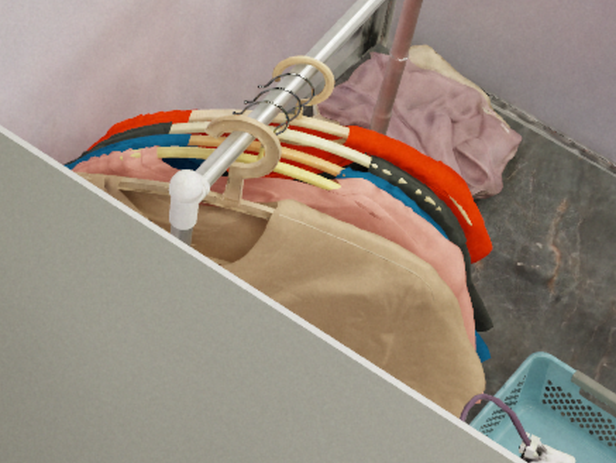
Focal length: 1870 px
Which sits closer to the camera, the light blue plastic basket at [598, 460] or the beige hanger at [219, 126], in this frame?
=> beige hanger
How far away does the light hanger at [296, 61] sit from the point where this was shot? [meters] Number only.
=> 1.93
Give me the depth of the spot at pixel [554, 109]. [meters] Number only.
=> 2.78
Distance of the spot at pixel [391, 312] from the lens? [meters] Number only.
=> 1.99
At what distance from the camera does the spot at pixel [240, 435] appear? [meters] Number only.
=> 1.34
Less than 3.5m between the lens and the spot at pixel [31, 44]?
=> yes
